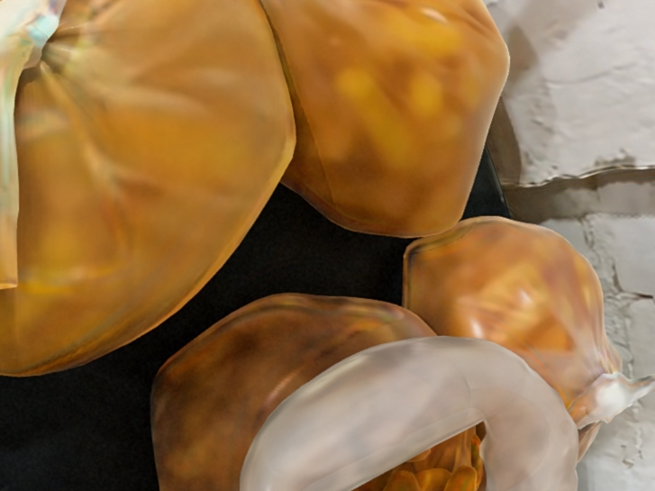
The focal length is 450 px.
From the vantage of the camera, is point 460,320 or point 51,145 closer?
point 51,145

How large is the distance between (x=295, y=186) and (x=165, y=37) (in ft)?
0.285

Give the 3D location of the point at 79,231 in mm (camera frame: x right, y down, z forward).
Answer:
(-52, -4, 84)

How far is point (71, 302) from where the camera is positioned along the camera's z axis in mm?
87

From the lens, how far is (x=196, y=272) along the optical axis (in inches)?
4.64

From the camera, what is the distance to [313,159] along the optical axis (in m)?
0.149

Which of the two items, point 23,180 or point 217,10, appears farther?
point 217,10

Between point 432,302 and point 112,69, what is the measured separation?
0.163 m

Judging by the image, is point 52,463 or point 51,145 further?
point 52,463

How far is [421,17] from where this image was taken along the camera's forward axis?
0.143m

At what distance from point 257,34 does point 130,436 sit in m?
0.171

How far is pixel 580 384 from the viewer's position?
0.176m

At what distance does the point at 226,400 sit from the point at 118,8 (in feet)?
0.384

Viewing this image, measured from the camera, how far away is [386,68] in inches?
5.44

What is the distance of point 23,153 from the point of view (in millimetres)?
72

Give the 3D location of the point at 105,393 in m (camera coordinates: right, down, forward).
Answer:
(-0.096, 0.064, 0.170)

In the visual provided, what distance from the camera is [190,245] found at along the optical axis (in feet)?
0.358
